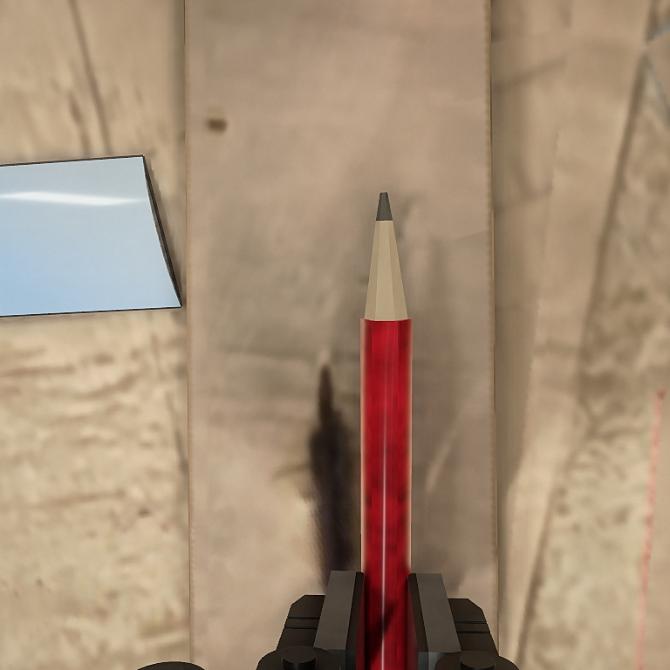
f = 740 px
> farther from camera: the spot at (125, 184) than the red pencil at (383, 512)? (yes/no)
yes
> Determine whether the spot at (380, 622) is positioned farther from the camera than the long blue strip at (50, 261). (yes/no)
no
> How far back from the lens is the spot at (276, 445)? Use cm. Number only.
16.4
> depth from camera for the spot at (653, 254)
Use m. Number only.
0.167
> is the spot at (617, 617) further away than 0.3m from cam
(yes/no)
no
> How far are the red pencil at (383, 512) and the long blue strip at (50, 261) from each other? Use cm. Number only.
9.9
